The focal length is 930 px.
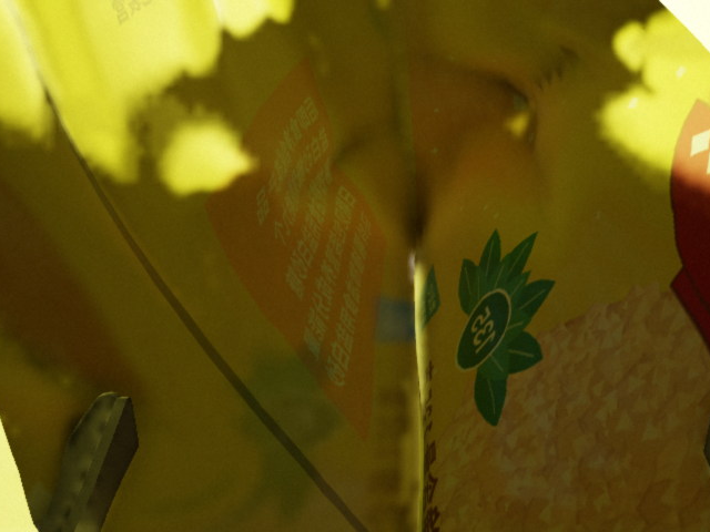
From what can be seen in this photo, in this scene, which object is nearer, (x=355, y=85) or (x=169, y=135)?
(x=169, y=135)

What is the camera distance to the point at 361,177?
19.2 cm

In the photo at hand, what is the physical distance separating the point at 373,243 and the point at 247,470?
8.6 cm

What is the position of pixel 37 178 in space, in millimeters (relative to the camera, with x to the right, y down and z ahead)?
(-30, -8, 88)

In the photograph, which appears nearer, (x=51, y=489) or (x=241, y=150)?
(x=51, y=489)

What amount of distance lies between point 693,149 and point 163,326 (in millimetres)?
66

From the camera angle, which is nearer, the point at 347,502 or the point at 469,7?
the point at 347,502

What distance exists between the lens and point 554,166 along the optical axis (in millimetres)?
148

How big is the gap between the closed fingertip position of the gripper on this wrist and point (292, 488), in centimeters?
2.6

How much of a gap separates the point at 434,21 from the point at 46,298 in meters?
0.110

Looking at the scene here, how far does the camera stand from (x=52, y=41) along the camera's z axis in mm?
99

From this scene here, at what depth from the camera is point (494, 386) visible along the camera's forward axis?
0.135 metres

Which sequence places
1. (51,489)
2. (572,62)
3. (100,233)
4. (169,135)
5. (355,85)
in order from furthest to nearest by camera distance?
(355,85)
(572,62)
(169,135)
(100,233)
(51,489)

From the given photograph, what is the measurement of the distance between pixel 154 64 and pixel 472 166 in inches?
3.16

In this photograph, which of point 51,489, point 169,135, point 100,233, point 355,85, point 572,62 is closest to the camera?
point 51,489

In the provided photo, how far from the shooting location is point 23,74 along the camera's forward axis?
3.52 inches

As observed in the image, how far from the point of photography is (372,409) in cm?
14.2

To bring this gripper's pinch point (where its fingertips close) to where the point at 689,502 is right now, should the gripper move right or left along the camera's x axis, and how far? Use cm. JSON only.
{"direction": "right", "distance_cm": 2.5}

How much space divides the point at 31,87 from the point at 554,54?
0.096 m

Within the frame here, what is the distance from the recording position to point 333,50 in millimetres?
180

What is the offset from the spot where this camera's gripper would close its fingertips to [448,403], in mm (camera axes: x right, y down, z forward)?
(8, 4, 54)

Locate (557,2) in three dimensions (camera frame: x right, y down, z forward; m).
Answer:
(0.032, -0.041, 0.145)

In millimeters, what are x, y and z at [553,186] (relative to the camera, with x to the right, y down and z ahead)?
(31, -13, 148)

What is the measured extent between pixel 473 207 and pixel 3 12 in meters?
0.103

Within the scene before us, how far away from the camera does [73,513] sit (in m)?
0.075

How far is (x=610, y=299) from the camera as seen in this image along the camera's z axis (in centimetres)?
11.9
